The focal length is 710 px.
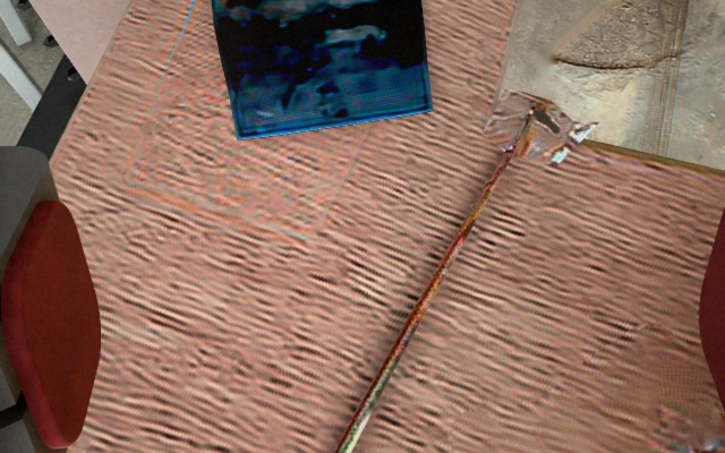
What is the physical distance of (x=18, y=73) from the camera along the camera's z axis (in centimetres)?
105.2

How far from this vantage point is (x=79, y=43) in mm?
562

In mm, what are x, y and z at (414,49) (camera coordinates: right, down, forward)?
(22, -75, 304)

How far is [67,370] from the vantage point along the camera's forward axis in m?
0.102

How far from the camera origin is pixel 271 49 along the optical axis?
0.306 metres

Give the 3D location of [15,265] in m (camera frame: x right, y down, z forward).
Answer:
(-0.044, 0.005, 0.090)

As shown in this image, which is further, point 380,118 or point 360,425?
point 380,118

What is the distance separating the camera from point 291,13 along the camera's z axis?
0.313 metres

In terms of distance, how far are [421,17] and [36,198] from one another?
0.235m

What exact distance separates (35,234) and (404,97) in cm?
21.5

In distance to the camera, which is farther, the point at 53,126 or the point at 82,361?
the point at 53,126

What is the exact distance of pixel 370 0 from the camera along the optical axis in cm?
31.4

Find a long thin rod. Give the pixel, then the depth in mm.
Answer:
(438, 278), 262 mm

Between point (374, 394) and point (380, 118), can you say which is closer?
point (374, 394)

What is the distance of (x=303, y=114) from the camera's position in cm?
29.4

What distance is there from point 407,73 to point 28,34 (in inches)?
45.47

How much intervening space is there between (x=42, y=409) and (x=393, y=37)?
244 millimetres

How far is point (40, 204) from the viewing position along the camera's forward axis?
10.3cm
